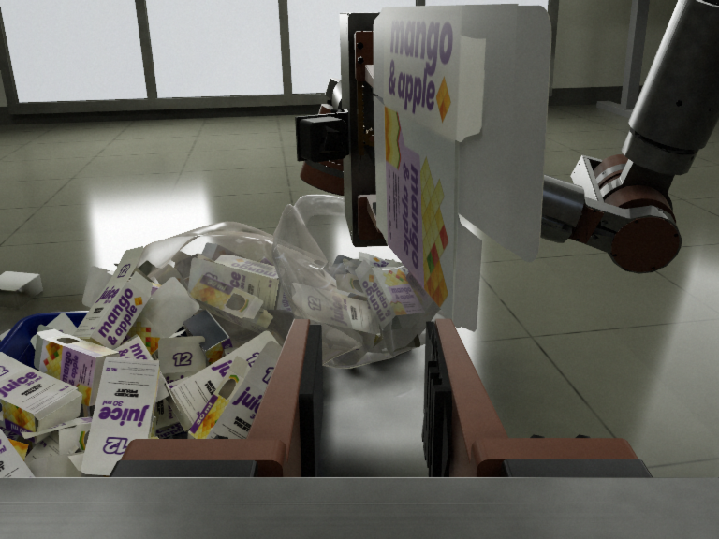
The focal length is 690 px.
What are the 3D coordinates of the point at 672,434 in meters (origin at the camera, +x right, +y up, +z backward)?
(0.450, -0.237, -0.993)

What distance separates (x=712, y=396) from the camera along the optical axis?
1.086m

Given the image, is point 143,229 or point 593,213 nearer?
point 593,213

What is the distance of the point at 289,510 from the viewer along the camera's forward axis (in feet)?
0.321

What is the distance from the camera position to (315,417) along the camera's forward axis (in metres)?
0.151

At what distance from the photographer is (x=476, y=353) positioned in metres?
1.235

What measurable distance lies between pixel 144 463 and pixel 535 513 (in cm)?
6.2

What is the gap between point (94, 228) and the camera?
6.514 feet

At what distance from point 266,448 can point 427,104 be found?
0.537ft

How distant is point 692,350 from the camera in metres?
1.228

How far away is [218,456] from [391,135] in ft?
0.682

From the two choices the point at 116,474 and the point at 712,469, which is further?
the point at 712,469

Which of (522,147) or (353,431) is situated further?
(353,431)

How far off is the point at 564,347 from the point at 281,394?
3.860 ft

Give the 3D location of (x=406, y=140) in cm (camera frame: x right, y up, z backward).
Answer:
(1.9, 5.2, -27.7)

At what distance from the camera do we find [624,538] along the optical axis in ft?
0.304

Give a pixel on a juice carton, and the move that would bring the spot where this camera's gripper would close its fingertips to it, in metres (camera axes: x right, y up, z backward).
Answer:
(22, 388), offset (-0.425, -0.124, -0.682)

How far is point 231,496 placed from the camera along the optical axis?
0.101 m
